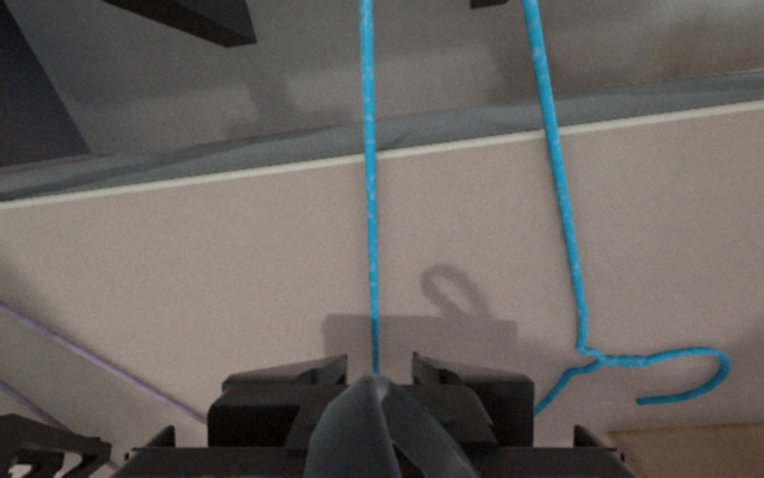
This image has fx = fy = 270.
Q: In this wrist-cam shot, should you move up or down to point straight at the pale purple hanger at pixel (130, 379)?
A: down
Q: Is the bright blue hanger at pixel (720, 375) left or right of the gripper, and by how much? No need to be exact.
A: 20 centimetres to the right
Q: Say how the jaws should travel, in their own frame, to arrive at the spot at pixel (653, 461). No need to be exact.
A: 17 centimetres to the right, 7 centimetres down, 1 centimetre forward
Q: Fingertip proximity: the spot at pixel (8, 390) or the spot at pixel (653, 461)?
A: the spot at pixel (653, 461)
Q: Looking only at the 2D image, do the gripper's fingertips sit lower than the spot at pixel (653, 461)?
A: no
